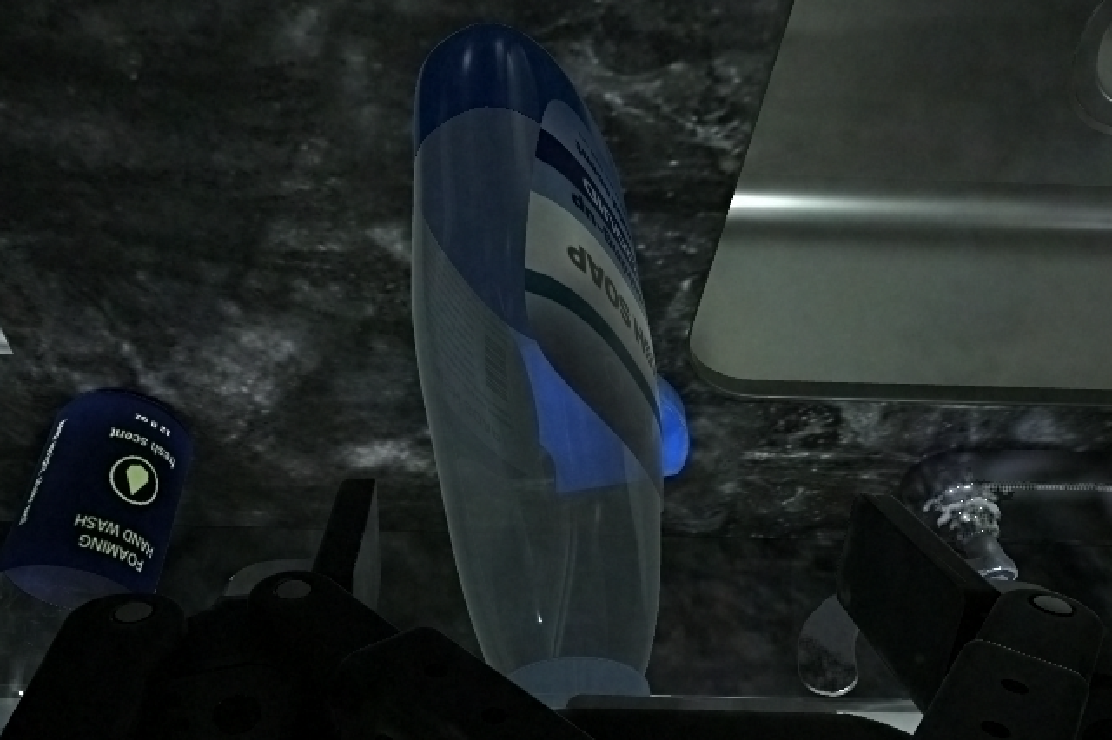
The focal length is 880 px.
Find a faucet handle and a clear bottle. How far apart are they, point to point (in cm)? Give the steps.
Faucet handle: at (817, 659), depth ≈ 44.1 cm
Clear bottle: at (581, 605), depth ≈ 17.6 cm
Gap in the image plane ≈ 17.0 cm
Depth gap = 44.1 − 17.6 = 26.5 cm
Straight-line distance = √(gap in the image plane² + depth gap²) = √(17.0² + 26.5²) = 31.5 cm
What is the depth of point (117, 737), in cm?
8.8
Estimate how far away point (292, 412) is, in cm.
43.7
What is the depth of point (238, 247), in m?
0.361
